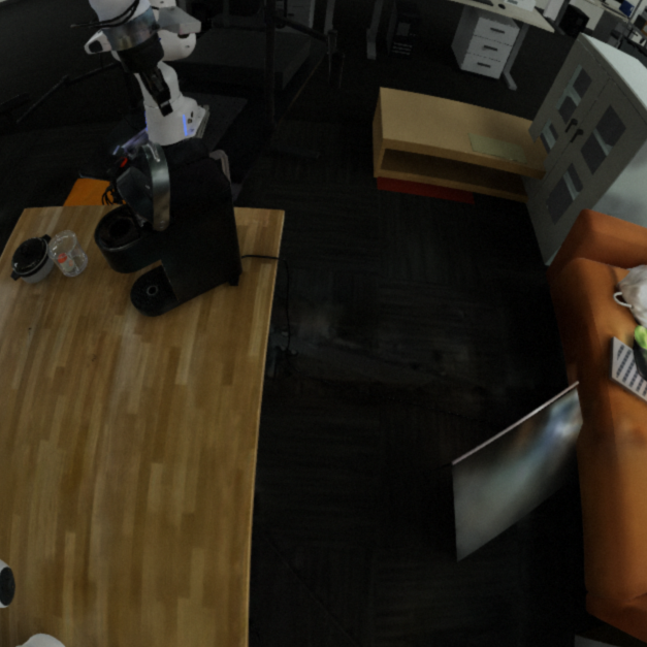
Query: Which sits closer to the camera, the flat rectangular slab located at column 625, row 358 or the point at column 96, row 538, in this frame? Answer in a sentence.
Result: Checking the flat rectangular slab located at column 625, row 358 against the point at column 96, row 538, the one with less depth is the point at column 96, row 538.
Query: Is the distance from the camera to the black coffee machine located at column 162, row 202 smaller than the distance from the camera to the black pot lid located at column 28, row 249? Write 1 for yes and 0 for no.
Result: 1
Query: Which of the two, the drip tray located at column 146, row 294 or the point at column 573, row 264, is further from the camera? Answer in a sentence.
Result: Seen from the camera, of the drip tray located at column 146, row 294 and the point at column 573, row 264 the further one is the point at column 573, row 264.
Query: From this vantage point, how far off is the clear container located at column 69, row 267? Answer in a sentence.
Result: The clear container located at column 69, row 267 lies at roughly 0.963 metres from the camera.
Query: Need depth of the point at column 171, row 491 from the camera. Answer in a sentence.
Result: The depth of the point at column 171, row 491 is 0.786 metres.
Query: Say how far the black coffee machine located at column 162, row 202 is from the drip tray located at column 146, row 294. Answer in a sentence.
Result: Measured in 3D, the distance from the black coffee machine located at column 162, row 202 to the drip tray located at column 146, row 294 is 0.367 metres.
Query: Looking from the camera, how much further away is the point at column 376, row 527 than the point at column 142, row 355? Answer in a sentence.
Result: In this image, the point at column 376, row 527 is behind the point at column 142, row 355 by roughly 0.520 metres.
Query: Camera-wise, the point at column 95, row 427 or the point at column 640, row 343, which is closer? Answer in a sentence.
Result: Comparing the point at column 95, row 427 and the point at column 640, row 343, the smaller distance from the camera belongs to the point at column 95, row 427.
